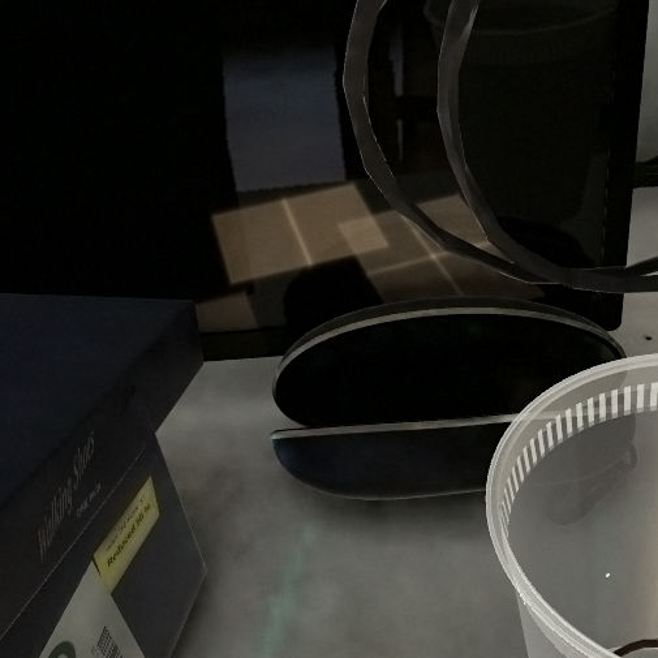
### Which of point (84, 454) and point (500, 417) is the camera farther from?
I think point (500, 417).

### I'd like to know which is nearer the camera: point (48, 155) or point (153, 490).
Should be point (153, 490).

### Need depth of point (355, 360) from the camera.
Estimated at 455 mm.

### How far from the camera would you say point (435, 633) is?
That's 373 mm.

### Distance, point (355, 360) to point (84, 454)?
Around 187 mm.

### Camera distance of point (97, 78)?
Somewhere near 384 mm.

